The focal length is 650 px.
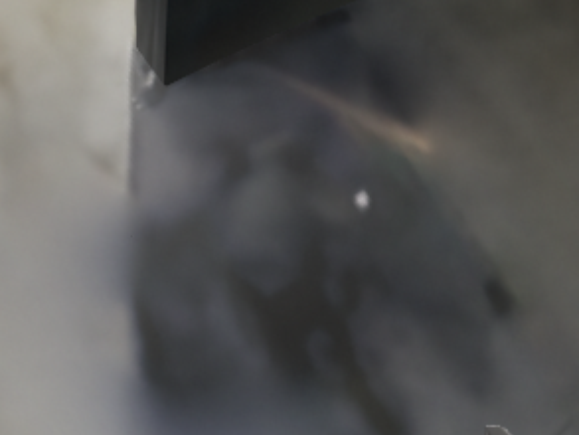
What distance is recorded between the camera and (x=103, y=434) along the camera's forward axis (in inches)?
34.14

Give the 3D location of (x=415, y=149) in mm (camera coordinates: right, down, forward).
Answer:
(208, -114, 1059)

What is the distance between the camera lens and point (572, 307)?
104.3cm

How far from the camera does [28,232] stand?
916 mm

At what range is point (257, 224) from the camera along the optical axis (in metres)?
0.981

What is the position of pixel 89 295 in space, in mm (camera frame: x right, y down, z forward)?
(-291, 109, 912)

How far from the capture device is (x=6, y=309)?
884 millimetres

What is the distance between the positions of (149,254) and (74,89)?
28.8 cm

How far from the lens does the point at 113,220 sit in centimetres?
94.4

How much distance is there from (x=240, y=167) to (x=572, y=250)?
59.3 centimetres

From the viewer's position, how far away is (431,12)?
113.4cm

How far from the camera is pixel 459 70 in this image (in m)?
1.114

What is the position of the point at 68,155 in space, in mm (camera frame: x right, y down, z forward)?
(-339, -95, 954)

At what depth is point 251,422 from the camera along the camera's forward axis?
2.979 feet
